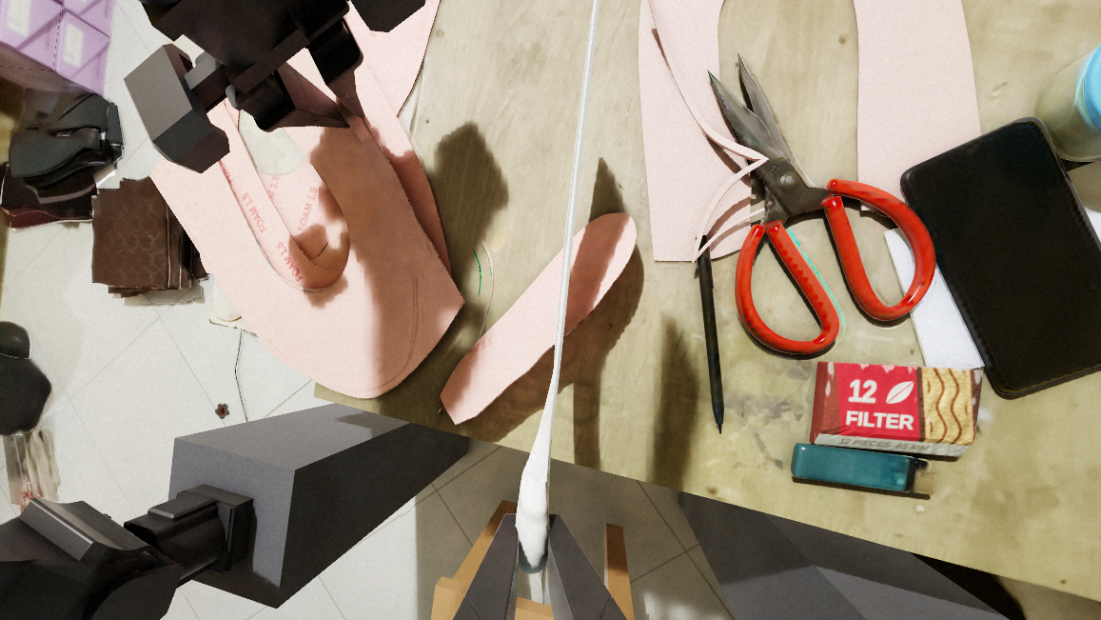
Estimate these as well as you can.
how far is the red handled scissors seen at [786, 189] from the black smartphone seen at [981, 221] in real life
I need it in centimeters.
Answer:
It's about 11.8 cm.
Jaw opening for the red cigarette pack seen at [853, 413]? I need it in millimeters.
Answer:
Probably around 60 mm.
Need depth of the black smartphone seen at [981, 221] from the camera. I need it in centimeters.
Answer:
The black smartphone seen at [981, 221] sits about 27.0 cm away.
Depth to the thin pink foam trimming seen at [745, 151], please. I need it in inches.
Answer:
I'd estimate 11.2 in.
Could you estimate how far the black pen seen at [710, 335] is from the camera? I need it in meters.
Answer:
It's about 0.305 m away.
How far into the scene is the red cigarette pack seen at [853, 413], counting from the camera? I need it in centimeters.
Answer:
That's 28.2 cm.
